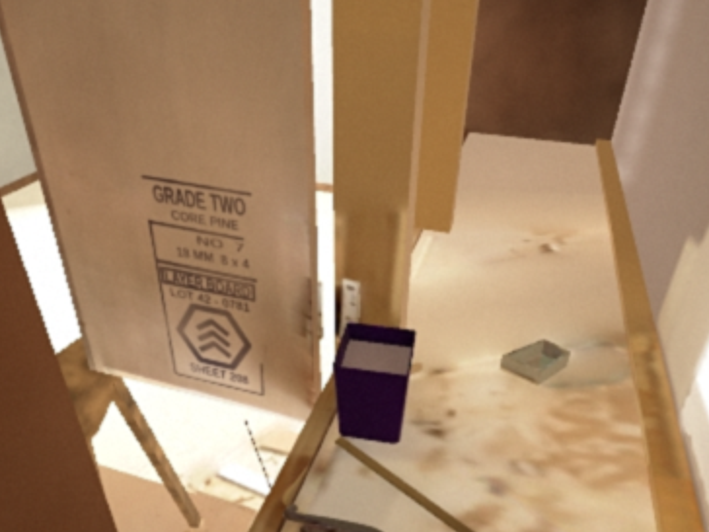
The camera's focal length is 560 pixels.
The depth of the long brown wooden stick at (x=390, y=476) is 54 cm.
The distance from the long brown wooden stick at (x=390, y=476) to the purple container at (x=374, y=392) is 8 cm.
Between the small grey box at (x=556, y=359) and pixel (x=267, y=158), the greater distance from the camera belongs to the small grey box at (x=556, y=359).
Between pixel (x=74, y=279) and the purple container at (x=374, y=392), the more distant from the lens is pixel (x=74, y=279).
